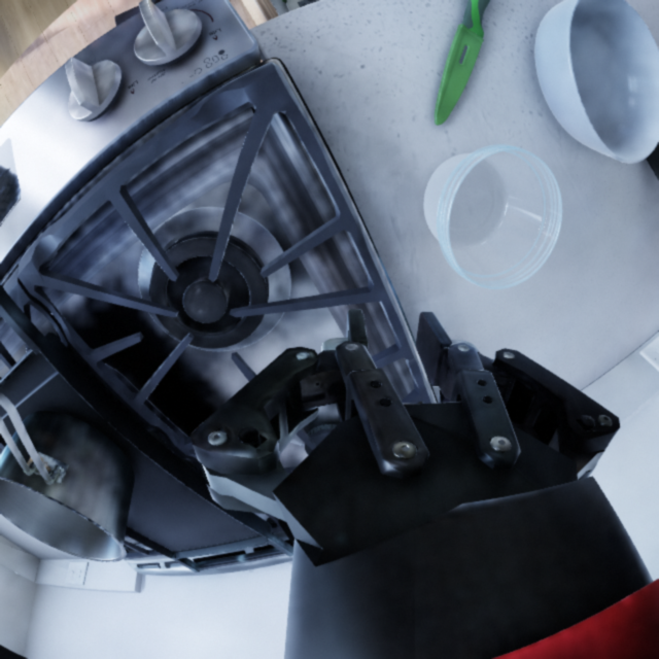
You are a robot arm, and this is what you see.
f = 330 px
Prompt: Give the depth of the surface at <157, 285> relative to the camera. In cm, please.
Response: Around 27.5 cm.

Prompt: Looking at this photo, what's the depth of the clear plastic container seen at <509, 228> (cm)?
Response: Around 28.1 cm.

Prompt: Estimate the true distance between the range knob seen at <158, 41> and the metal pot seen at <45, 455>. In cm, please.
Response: Around 33.5 cm.

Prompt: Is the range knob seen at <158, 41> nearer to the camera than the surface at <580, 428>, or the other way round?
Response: The surface at <580, 428>.

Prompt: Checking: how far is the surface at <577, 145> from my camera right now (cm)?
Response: Around 25.2 cm.

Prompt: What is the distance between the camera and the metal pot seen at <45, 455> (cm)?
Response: Around 20.6 cm.

